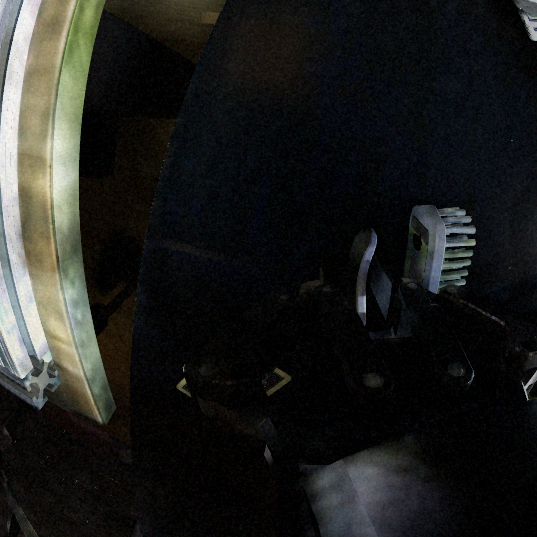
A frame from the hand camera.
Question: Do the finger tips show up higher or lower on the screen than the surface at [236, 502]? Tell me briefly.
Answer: The finger tips are higher in the image.

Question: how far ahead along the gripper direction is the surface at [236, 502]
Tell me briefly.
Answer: That'd be 10 mm.

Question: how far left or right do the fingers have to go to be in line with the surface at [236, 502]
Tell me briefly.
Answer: Around 124 mm to the left.

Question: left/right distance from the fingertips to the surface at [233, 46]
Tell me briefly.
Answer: 68 mm to the left, approximately.

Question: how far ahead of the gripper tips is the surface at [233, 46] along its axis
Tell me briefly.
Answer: It's 18 mm.

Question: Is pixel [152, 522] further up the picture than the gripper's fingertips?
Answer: No.

